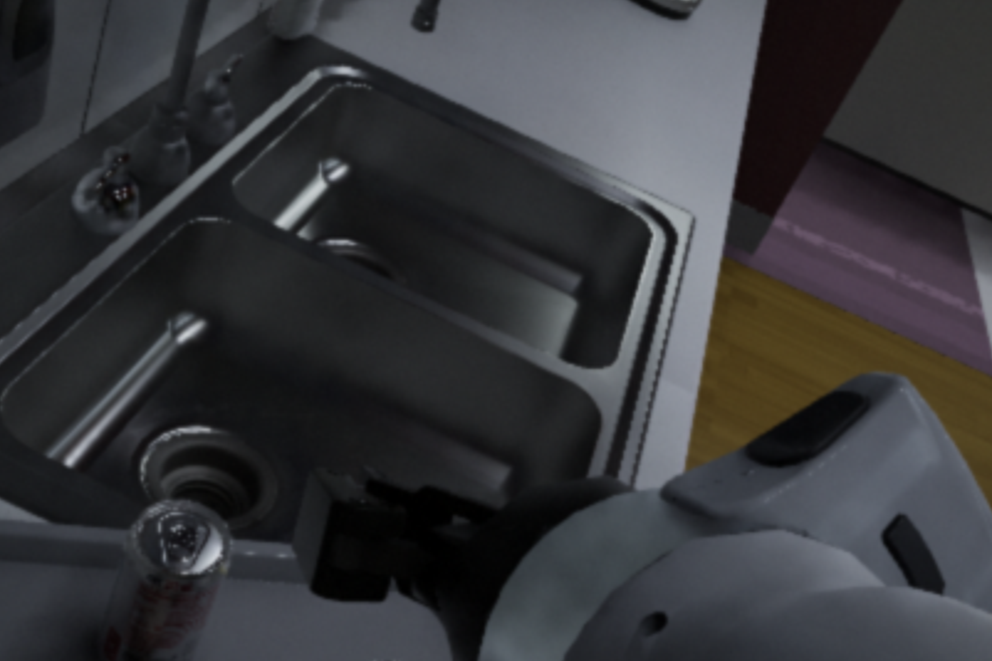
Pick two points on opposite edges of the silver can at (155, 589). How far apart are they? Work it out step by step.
Actual size ≈ 5.5 cm
Opposite edges: (116, 575), (212, 610)
Apparent size = √((212 - 116)² + (610 - 575)²) = 102 px
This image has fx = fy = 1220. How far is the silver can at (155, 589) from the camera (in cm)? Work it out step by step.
Depth = focal length × actual size / apparent size = 1220 × 5.5 / 102 = 65.8 cm
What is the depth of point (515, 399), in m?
1.14
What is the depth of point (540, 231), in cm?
148.3
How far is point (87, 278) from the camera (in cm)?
98.5
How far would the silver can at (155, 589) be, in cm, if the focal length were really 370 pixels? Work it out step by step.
Depth = focal length × actual size / apparent size = 370 × 5.5 / 102 = 20.0 cm
